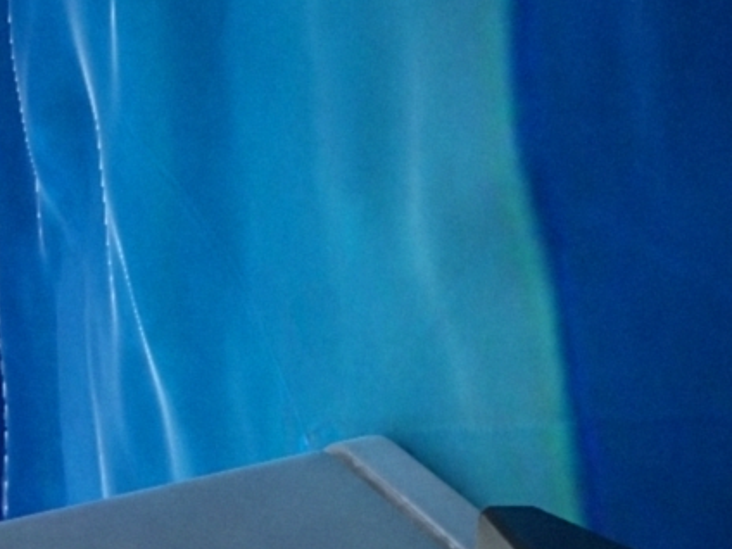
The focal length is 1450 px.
Measured from the camera, the farther of the surface at (644, 289) and the surface at (522, 523) is the surface at (644, 289).
Looking at the surface at (529, 461) and the surface at (154, 208), what sits nearer the lens is the surface at (529, 461).
As the crow flies, the surface at (204, 211) to the surface at (529, 461) is 96 millimeters.
Between the surface at (204, 211) and the surface at (335, 157), the one that comes first in depth is the surface at (335, 157).
The photo places the surface at (396, 114) at a depth of 202 millimeters.
Measured point to point, the surface at (396, 114) and the surface at (522, 523) are 103 millimeters apart.
The segment joining the surface at (154, 208) and the surface at (335, 157) has a length of 64 millimeters.
